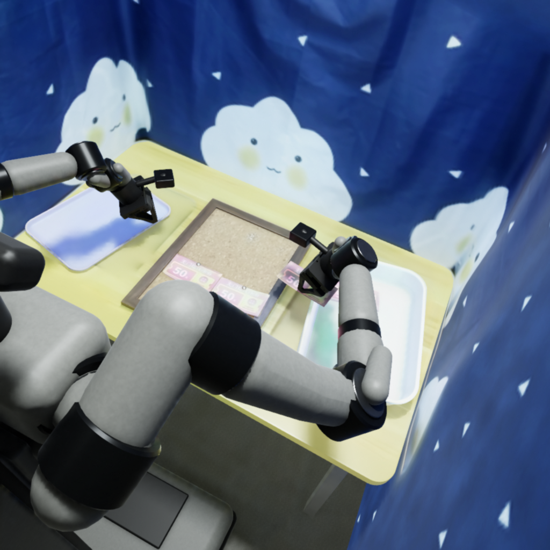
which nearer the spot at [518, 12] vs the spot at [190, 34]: The spot at [518, 12]
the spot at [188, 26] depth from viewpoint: 113.8cm
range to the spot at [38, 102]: 102.8cm
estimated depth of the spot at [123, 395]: 41.2cm
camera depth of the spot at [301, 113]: 116.9cm
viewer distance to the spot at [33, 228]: 115.3cm
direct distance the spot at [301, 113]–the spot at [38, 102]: 60.1cm
